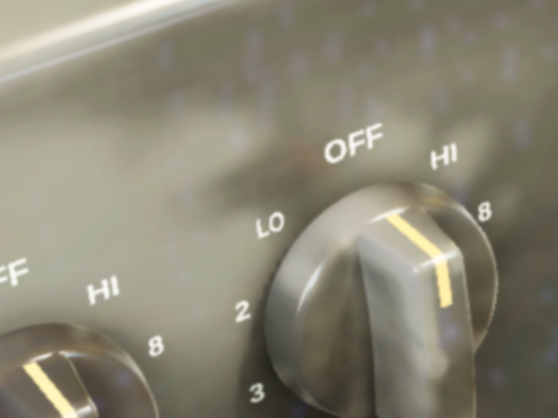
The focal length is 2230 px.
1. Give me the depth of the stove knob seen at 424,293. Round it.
That's 40 cm.
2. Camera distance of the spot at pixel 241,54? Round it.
The spot at pixel 241,54 sits about 39 cm away.
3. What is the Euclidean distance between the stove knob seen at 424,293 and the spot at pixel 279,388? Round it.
Looks like 4 cm.
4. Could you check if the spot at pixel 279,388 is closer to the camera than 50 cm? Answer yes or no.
yes
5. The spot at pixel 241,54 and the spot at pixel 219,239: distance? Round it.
Approximately 4 cm.
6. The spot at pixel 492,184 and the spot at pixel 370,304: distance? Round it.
Close to 4 cm.
